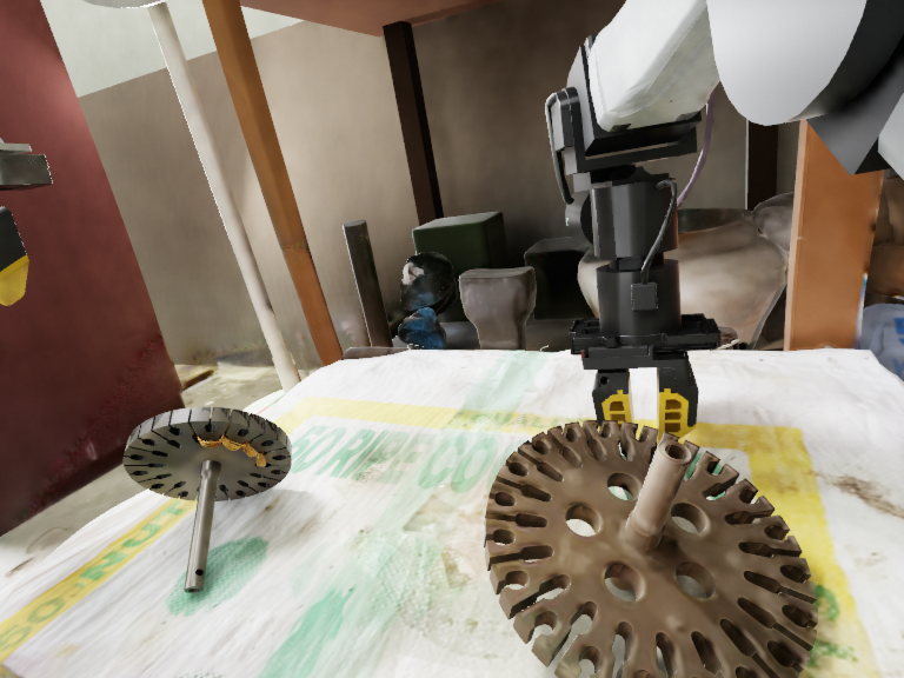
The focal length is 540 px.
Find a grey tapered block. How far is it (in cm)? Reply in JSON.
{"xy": [490, 299], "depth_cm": 73.0}
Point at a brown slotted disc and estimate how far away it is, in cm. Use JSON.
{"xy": [776, 618], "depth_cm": 26.3}
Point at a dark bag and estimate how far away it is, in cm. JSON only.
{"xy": [433, 271], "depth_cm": 92.2}
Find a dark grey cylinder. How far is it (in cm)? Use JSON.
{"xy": [371, 286], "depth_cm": 89.3}
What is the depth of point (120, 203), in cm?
175.5
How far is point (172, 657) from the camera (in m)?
0.329
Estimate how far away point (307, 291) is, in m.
0.919
